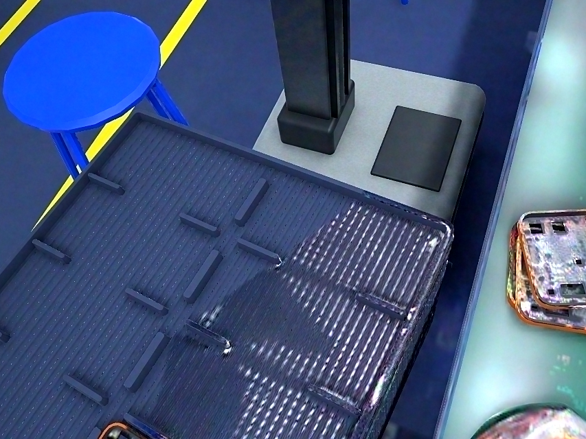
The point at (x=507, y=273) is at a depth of 42.6 cm.
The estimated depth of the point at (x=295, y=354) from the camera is 44.4 cm.
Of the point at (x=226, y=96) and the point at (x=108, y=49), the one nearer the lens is the point at (x=108, y=49).
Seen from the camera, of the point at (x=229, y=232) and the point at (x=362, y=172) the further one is the point at (x=362, y=172).
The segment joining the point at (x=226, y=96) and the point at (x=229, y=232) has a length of 114.0 cm.
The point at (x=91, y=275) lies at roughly 51.0 cm from the camera.
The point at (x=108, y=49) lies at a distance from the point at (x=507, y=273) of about 87.3 cm.
